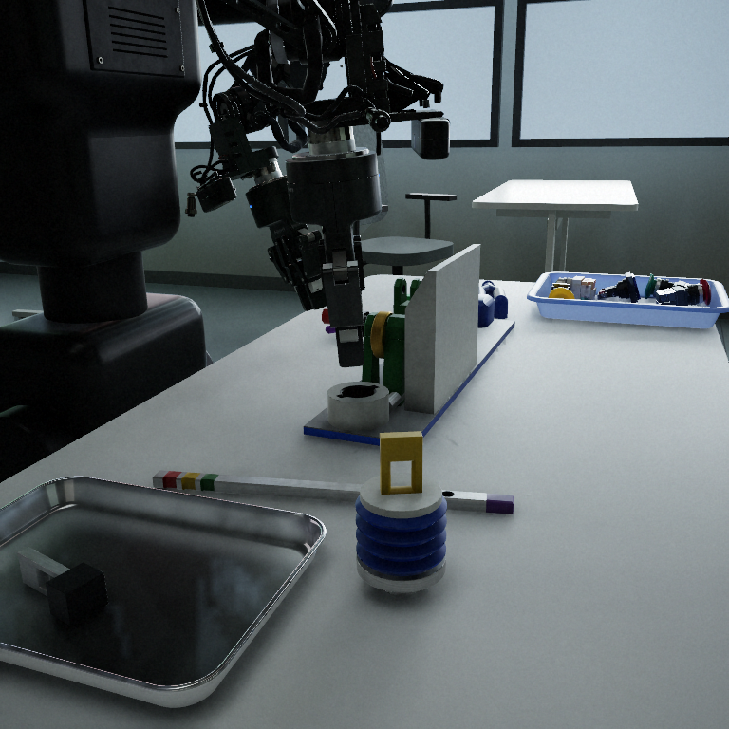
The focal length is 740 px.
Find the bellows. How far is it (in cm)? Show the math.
Pixel: (399, 504)
Opposite edges: (399, 431), (402, 594)
Span in the image = sqrt((402 - 399)^2 + (594 - 431)^2) = 163 px
Real span ≈ 9.7 cm
Depth = focal length * real span / span in the image = 740 * 9.7 / 163 = 44.0 cm
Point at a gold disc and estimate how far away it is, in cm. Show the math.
Pixel: (379, 326)
Opposite edges: (375, 356), (383, 311)
Span in the image = sqrt((383 - 375)^2 + (356 - 311)^2) = 46 px
Real span ≈ 4.6 cm
Depth = focal length * real span / span in the image = 740 * 4.6 / 46 = 74.0 cm
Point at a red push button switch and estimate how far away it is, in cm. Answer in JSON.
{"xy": [679, 294], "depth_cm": 112.3}
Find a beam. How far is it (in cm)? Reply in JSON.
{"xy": [164, 478], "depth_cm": 59.5}
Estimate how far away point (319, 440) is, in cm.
68.4
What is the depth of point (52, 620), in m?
0.437
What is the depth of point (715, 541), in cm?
51.0
